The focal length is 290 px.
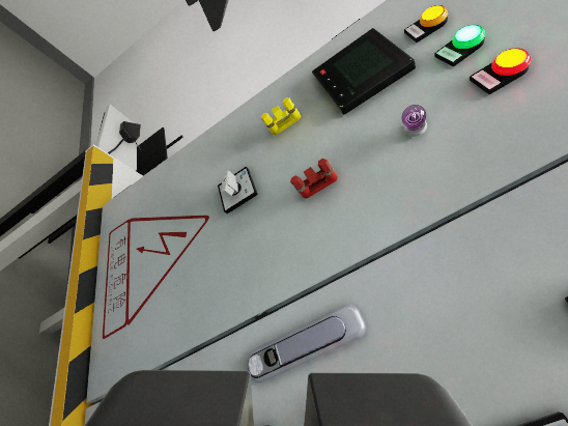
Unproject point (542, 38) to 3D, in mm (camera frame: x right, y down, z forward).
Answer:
(251, -169, 285)

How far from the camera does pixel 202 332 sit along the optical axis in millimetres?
323

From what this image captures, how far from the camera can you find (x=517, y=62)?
0.27m

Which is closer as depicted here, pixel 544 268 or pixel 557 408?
pixel 557 408

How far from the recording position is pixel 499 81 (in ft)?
0.92

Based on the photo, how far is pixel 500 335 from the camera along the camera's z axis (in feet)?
0.69

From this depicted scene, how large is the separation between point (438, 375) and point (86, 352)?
0.42 meters

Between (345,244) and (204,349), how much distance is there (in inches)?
7.35

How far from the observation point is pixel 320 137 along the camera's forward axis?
36.3 centimetres

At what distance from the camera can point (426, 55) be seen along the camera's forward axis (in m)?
0.34

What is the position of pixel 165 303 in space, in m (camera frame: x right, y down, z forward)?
(-0.150, 0.113, 0.366)

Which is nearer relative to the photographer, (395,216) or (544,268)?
(544,268)

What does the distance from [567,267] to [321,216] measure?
19.2 cm

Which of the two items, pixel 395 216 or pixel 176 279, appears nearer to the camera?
pixel 395 216

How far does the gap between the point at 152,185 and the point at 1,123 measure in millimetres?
1375

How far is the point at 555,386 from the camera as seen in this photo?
0.19 m

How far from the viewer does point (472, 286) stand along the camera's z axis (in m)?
0.23

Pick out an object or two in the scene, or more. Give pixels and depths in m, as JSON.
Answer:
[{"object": "black electronic gadget", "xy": [132, 126], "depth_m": 0.985}]
